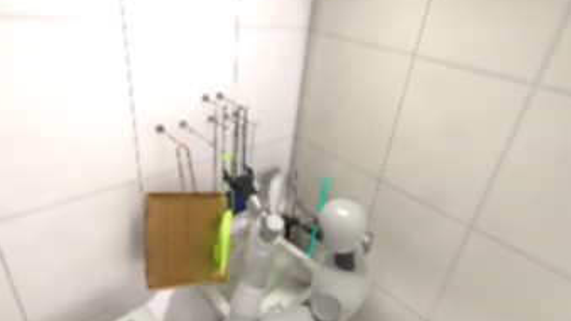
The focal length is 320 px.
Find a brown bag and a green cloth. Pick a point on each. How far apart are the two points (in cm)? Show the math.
Brown bag: pixel (171, 244), depth: about 126.4 cm
Green cloth: pixel (225, 220), depth: about 131.6 cm
Gap in the image plane: about 21.6 cm
Depth gap = 131.6 - 126.4 = 5.2 cm
Total distance = sqrt(gap in the image plane^2 + depth gap^2) = sqrt(21.6^2 + 5.2^2) = 22.2 cm
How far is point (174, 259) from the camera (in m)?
1.28
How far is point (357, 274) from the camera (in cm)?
122.9
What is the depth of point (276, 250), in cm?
192.8
